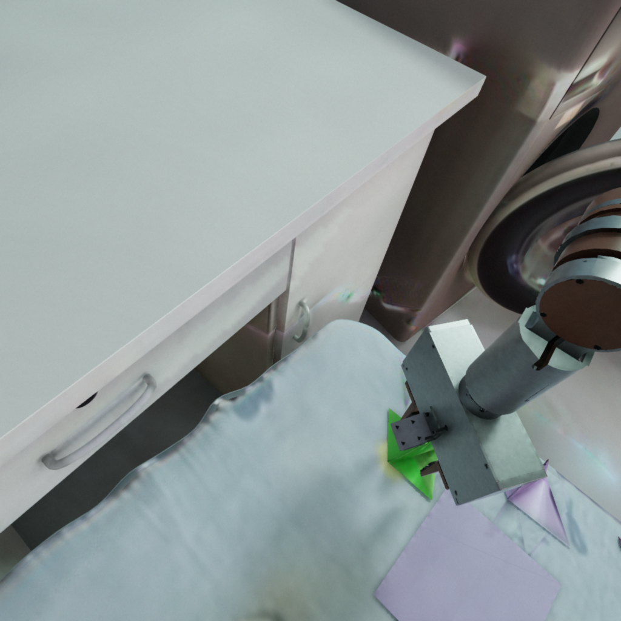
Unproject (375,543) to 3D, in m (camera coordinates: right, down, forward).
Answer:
(0.072, 0.258, 0.478)

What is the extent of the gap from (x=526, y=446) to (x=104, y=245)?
14.76 inches

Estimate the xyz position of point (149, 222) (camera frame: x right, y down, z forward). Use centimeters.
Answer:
(-13.8, -7.5, 36.9)

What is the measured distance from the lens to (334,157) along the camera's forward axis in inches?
17.54

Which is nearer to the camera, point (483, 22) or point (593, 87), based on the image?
point (483, 22)

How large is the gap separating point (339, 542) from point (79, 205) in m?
0.428

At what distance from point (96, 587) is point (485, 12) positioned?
840 mm

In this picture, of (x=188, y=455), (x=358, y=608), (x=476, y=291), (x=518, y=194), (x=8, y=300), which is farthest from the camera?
(x=476, y=291)

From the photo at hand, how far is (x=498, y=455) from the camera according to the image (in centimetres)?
33.6

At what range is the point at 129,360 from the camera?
320 mm

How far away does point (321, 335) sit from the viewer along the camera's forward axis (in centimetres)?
61.2

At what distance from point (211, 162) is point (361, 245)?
1.004 feet

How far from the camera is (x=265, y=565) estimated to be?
0.454 metres

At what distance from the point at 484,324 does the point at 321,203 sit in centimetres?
99.6

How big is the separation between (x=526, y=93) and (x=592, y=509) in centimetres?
55.5

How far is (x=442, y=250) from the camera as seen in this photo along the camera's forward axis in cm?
88.1

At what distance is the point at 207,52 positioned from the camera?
529 mm

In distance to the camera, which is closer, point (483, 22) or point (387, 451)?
point (387, 451)

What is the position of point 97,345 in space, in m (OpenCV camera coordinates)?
(-0.149, 0.024, 0.302)

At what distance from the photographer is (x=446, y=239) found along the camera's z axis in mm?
860

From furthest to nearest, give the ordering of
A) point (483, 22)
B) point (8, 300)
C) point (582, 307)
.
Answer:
point (483, 22) → point (8, 300) → point (582, 307)

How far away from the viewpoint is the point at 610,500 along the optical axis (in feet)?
3.372

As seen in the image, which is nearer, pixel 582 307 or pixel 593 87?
pixel 582 307
